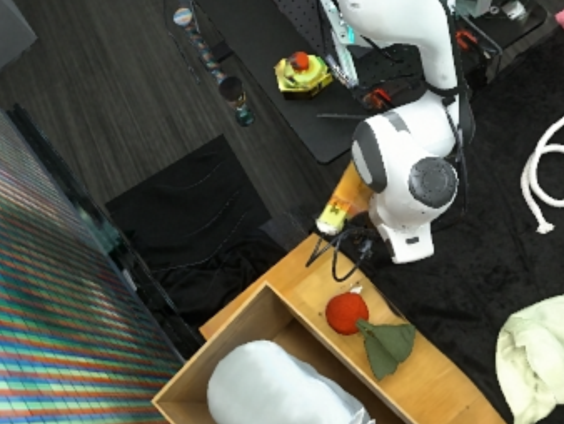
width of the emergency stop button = 0.4 ft
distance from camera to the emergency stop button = 4.3 ft
